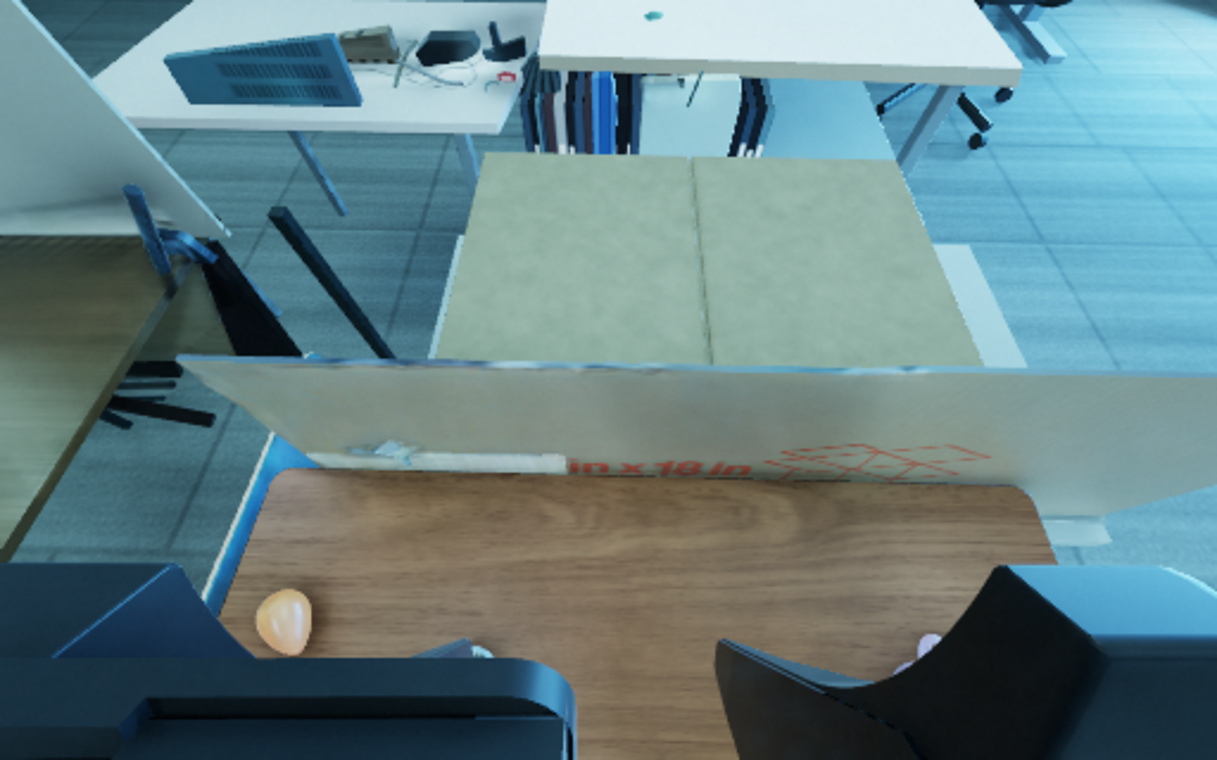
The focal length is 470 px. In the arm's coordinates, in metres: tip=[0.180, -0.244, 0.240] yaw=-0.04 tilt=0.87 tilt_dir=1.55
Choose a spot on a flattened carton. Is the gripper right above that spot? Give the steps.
Flattened carton: at (471, 409)
Going straight down, the gripper lands at: (601, 648)
Error right in the image ≈ -0.083 m
Error up in the image ≈ 0.133 m
Image right, in the arm's axes = (cos(yaw), sin(yaw)) = (cos(-0.04), sin(-0.04)) = (0.999, -0.040)
Image up, in the arm's axes = (-sin(yaw), cos(yaw)) = (0.040, 0.999)
Move = error right × image right + error up × image up = -0.083 × (0.999, -0.040) + 0.133 × (0.040, 0.999) = (-0.078, 0.136) m
New position = tip + move = (0.180, -0.244) + (-0.078, 0.136) = (0.102, -0.108) m
Distance to move = √((-0.078)² + 0.136²) = 0.157 m
Lined up (within 0.02 m)? 0.157 ≥ 0.02, so no
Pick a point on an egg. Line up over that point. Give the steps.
Egg: at (293, 625)
Going straight down, the gripper lands at: (601, 648)
Error right in the image ≈ -0.210 m
Error up in the image ≈ 0.013 m
Image right, in the arm's axes = (cos(yaw), sin(yaw)) = (cos(-0.04), sin(-0.04)) = (0.999, -0.040)
Image up, in the arm's axes = (-sin(yaw), cos(yaw)) = (0.040, 0.999)
Move = error right × image right + error up × image up = -0.210 × (0.999, -0.040) + 0.013 × (0.040, 0.999) = (-0.209, 0.021) m
New position = tip + move = (0.180, -0.244) + (-0.209, 0.021) = (-0.029, -0.223) m
Distance to move = √((-0.209)² + 0.021²) = 0.210 m
Lined up to begin with (within 0.02 m)? 0.210 ≥ 0.02, so no
